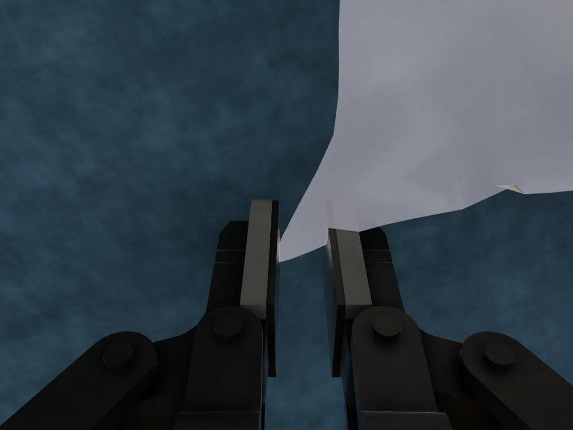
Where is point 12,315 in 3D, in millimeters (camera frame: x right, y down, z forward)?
(-92, 34, 189)

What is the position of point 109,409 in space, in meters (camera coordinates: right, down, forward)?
(-0.028, 0.030, 0.088)

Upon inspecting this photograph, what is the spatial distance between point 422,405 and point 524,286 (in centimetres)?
11.6

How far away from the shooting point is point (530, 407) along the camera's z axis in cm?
8.8

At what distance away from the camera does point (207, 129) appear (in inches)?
6.27

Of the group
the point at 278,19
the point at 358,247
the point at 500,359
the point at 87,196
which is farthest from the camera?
the point at 87,196

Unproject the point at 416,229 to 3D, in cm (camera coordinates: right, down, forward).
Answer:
(4.1, 0.4, 17.7)

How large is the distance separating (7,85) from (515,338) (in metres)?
0.181

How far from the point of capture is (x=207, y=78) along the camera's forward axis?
152mm

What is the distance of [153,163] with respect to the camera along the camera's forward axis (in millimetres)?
164

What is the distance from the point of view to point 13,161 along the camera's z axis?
16.2 centimetres

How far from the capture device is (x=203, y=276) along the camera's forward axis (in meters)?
0.183

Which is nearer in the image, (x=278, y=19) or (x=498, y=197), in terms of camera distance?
(x=278, y=19)

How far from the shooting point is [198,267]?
7.16 inches

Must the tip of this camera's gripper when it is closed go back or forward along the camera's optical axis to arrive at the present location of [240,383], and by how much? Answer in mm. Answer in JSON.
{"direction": "back", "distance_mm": 45}

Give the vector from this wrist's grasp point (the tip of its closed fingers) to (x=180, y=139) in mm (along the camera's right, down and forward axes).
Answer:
(-34, -29, 23)

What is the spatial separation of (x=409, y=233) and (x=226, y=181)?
5.9 cm

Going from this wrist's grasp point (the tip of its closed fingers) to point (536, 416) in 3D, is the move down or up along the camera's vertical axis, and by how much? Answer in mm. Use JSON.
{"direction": "down", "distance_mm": 23}

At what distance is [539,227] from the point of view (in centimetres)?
17.7

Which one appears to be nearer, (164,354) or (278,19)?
(164,354)

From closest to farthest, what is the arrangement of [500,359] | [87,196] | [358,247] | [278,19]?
[500,359]
[358,247]
[278,19]
[87,196]

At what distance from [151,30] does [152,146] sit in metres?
0.032

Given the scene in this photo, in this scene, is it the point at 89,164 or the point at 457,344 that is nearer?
the point at 457,344

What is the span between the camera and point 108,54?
148 mm

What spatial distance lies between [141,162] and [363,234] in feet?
0.234

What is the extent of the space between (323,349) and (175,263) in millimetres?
61

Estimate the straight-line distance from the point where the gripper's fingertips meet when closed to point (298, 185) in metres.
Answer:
0.036
